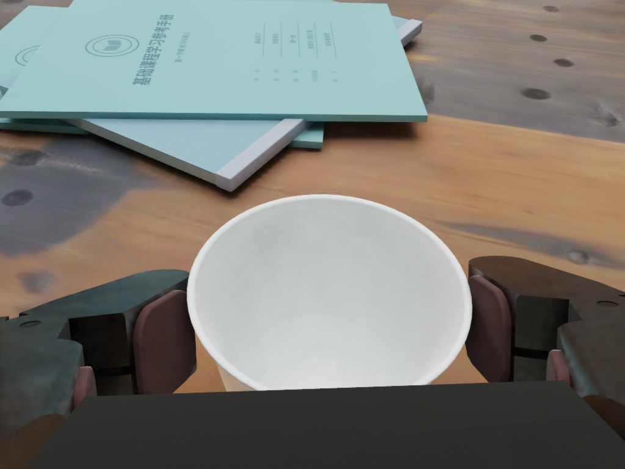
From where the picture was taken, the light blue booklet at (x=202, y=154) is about 0.363 m away.
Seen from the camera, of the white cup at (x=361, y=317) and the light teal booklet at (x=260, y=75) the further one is the light teal booklet.
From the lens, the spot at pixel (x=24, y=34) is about 0.506 m away.
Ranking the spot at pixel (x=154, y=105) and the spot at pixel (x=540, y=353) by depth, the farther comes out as the spot at pixel (x=154, y=105).
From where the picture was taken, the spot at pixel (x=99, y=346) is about 0.155 m away.
